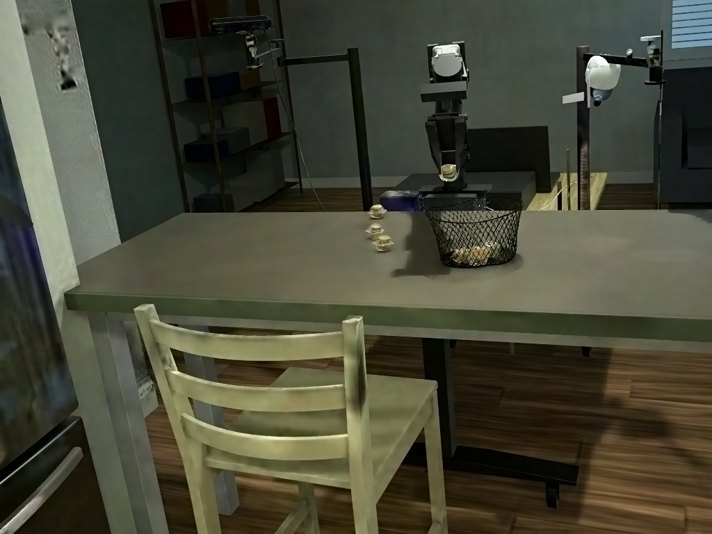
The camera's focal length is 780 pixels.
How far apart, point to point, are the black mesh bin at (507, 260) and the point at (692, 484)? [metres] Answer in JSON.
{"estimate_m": 1.20}
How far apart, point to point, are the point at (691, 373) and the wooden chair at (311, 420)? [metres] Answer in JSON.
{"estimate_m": 1.88}
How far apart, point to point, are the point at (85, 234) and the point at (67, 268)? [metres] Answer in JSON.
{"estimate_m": 1.09}
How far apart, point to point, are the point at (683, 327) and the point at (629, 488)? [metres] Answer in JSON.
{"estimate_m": 1.25}
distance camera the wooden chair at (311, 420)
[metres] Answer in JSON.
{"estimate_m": 1.63}
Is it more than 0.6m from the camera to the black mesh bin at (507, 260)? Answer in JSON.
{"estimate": true}
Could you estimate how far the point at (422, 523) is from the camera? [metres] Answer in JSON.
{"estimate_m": 2.25}
